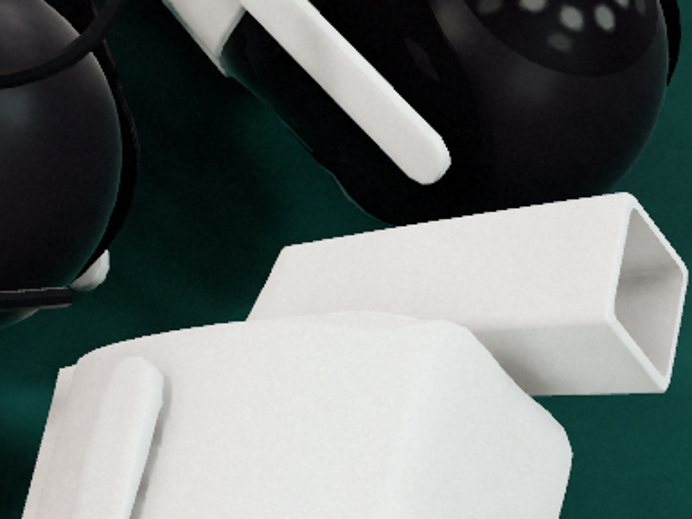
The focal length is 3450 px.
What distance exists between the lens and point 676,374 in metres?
0.921

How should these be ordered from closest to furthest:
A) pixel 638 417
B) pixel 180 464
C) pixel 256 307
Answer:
pixel 180 464
pixel 256 307
pixel 638 417

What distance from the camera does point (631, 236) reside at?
80.3cm

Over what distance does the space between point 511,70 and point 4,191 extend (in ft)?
0.435

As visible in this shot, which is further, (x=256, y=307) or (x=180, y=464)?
(x=256, y=307)

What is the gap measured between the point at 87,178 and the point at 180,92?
115 millimetres

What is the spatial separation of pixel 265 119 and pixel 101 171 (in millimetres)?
109

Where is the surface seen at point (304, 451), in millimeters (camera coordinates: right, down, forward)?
(-9, 42, 751)

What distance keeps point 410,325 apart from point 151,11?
0.242 meters

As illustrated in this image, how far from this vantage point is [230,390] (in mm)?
761

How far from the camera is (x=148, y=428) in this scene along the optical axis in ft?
2.488

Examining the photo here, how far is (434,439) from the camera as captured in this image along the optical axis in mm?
762

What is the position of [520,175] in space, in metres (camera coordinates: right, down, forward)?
(0.045, -0.022, 0.884)

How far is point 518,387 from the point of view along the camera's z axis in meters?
0.793

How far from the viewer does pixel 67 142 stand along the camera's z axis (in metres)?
0.851

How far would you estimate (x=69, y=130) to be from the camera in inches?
33.53

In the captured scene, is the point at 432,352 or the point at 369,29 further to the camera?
the point at 369,29

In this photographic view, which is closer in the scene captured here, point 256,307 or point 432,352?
point 432,352

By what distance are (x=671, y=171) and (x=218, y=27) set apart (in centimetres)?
14.2

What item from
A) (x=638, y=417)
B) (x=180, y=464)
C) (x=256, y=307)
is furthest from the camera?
(x=638, y=417)

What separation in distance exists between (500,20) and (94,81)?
0.340ft

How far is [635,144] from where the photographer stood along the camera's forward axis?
902 millimetres

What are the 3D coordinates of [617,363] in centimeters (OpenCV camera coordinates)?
(6.2, 2.4, 78.9)
